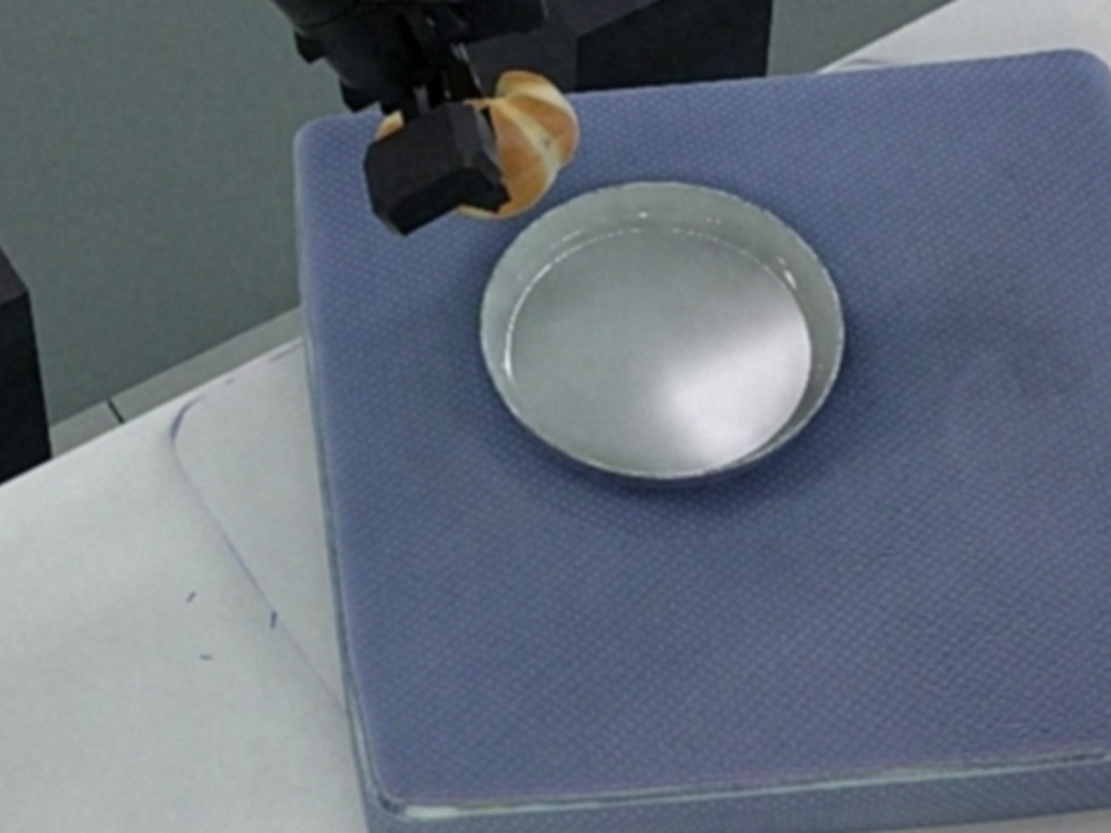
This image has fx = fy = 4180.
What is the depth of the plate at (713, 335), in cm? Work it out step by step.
Physical size ≈ 18.1 cm
Edges: (480, 335), (843, 335)
Apparent size = 843 − 480 = 363 px
Depth = focal length × physical size / apparent size = 4180 × 18.1 / 363 = 208.4 cm
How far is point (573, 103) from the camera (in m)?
2.208
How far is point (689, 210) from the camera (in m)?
2.144
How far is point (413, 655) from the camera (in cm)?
201.1
